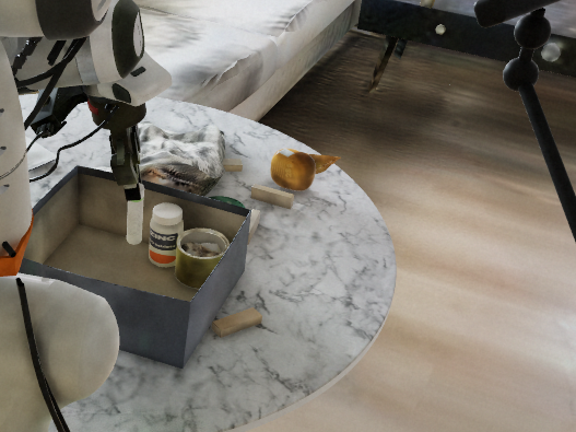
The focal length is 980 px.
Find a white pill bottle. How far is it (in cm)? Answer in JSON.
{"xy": [165, 250], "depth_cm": 156.1}
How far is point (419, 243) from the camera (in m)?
3.039
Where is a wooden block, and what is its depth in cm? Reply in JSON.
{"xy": [230, 323], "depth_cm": 145.3}
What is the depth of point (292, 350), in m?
1.432
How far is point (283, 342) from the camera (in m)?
1.445
